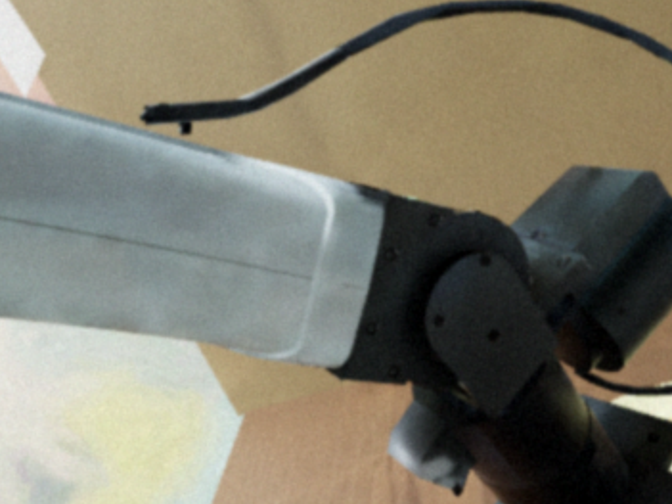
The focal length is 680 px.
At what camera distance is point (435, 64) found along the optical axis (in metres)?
0.569

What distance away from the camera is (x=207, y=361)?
72.2 cm

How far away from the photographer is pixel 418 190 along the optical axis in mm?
614

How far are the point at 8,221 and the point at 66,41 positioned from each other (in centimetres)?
49.3

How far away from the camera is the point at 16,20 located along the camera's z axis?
23.40 inches

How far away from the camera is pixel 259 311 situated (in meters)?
0.186

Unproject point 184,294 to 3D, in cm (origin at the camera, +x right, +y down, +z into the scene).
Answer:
(-4.0, 1.2, 17.9)

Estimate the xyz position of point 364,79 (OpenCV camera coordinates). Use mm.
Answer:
(23, -136, 581)

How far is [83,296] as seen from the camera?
16.8 centimetres

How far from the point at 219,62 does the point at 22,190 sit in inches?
17.85

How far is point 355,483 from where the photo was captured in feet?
1.861

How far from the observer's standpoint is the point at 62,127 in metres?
0.163

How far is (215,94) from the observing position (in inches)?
23.69

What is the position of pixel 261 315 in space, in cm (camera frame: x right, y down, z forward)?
(-2.1, 1.8, 18.6)
